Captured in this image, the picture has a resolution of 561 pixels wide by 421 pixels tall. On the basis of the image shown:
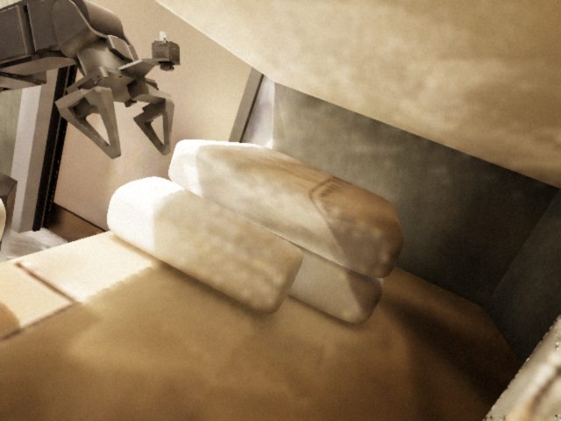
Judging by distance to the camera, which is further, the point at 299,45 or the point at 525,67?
the point at 299,45

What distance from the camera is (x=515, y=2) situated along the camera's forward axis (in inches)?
3.76

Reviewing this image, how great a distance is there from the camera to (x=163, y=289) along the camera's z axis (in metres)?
0.32

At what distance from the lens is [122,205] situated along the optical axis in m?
0.35

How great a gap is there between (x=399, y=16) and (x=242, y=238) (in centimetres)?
24.2

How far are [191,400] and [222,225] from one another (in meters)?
0.17

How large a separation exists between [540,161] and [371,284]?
233 millimetres

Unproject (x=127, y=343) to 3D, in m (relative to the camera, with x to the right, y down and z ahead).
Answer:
(-0.116, 0.101, 0.243)

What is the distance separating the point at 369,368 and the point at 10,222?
0.82 metres

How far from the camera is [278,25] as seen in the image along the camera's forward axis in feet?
0.74

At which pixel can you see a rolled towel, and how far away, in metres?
[249,258], 0.318 metres

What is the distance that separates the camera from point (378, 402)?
0.925 ft

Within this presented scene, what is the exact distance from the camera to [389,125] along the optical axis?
615mm

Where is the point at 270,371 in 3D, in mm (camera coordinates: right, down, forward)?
(-8, 135, 269)

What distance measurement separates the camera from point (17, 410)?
0.576 ft

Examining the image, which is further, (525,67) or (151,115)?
(151,115)

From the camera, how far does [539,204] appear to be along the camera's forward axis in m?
0.56

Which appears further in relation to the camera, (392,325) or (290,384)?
(392,325)
